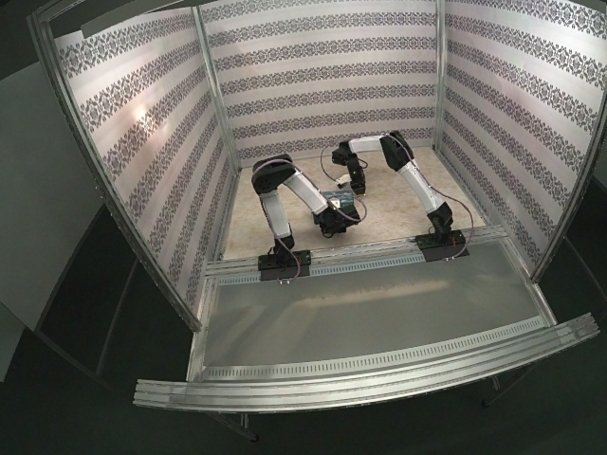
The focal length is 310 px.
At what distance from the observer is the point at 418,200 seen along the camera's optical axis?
51.99 inches

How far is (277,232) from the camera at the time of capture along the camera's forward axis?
40.08 inches

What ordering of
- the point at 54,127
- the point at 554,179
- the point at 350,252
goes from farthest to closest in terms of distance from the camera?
the point at 54,127 → the point at 350,252 → the point at 554,179

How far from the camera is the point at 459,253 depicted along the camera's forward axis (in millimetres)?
1039

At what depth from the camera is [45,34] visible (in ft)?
1.122

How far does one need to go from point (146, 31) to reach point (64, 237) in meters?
1.259

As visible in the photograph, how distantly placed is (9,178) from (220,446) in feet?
5.610

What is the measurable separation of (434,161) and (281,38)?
39.94 inches

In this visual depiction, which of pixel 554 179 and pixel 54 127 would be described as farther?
pixel 54 127

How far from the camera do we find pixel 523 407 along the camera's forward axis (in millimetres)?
1167

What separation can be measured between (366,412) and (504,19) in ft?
6.022

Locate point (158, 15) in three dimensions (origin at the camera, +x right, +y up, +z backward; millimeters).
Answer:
(-510, 747, -830)

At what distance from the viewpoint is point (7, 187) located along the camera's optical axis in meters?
0.982

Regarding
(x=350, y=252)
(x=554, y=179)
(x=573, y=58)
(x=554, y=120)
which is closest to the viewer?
(x=573, y=58)

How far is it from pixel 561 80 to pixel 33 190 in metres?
2.235

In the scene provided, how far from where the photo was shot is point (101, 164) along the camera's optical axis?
0.554 metres

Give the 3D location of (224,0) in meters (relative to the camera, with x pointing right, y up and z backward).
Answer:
(-0.368, 1.055, -1.138)

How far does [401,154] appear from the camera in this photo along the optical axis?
103.3cm

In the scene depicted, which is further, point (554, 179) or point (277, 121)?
point (277, 121)

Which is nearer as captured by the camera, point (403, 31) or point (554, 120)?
point (554, 120)

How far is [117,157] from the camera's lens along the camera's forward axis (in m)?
0.648

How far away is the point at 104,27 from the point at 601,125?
1.109 meters

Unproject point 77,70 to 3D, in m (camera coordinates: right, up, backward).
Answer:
(-0.481, 0.334, -0.476)
